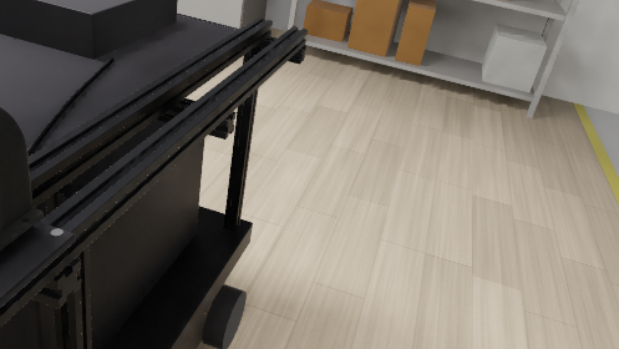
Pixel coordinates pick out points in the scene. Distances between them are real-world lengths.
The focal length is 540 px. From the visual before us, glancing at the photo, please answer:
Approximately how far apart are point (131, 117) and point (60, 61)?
9.22 inches

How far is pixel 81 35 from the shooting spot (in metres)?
0.781

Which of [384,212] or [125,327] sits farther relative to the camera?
[384,212]

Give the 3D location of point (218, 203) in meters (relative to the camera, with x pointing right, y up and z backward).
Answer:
(-0.299, -0.095, -1.786)

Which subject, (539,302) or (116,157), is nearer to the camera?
(116,157)

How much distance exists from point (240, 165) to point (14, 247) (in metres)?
0.790

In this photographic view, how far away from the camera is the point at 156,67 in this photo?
812 millimetres

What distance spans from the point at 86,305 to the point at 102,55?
371 mm

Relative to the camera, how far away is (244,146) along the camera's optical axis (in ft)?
3.796

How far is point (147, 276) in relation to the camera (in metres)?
1.034

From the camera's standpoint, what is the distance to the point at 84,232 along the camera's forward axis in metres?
0.464

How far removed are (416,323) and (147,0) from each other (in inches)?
41.78

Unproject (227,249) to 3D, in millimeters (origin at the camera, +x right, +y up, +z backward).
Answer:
(-183, -166, -1214)

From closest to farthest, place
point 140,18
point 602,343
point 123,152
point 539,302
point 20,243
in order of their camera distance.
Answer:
point 20,243 → point 140,18 → point 123,152 → point 602,343 → point 539,302

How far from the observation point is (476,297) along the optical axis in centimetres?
161.3

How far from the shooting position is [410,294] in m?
1.572

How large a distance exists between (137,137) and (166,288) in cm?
30.5

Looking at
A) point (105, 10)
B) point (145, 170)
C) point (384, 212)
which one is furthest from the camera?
point (384, 212)

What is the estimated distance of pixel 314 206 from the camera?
187.0 centimetres

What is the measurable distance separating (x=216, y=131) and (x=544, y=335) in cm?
121.6

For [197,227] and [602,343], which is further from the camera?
[602,343]

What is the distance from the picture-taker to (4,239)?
0.379m

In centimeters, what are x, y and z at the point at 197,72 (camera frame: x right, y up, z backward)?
(-16.0, 14.5, -76.7)
